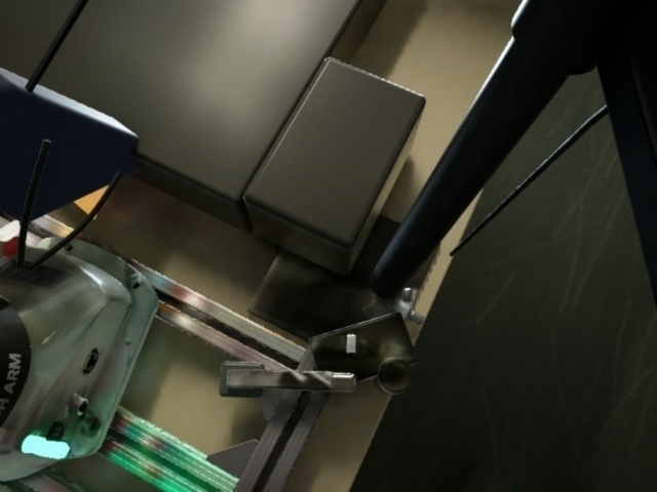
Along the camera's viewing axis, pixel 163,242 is 579 mm out.
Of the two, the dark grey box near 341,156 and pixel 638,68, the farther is the dark grey box near 341,156.
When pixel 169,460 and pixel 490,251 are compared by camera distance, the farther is pixel 490,251.
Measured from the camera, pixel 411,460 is 1386 mm away.
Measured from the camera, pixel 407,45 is 664 mm away.
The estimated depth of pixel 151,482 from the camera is 470 mm.
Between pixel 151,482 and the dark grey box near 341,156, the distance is 338 mm.
